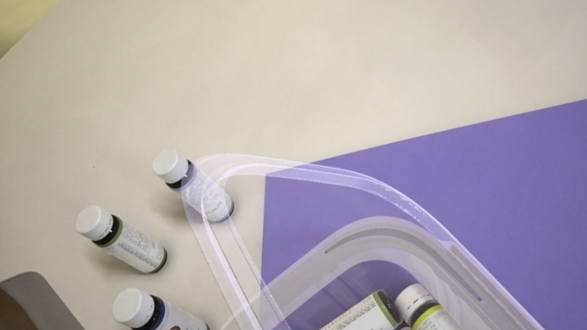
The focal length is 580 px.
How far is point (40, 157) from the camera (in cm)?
57.9
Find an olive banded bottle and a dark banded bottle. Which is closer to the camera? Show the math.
Olive banded bottle: at (121, 240), depth ≈ 40.9 cm
Dark banded bottle: at (169, 317), depth ≈ 36.3 cm
Comparison: 36.3 < 40.9
Closer: dark banded bottle
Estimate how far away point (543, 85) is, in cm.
41.1
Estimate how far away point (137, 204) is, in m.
0.50
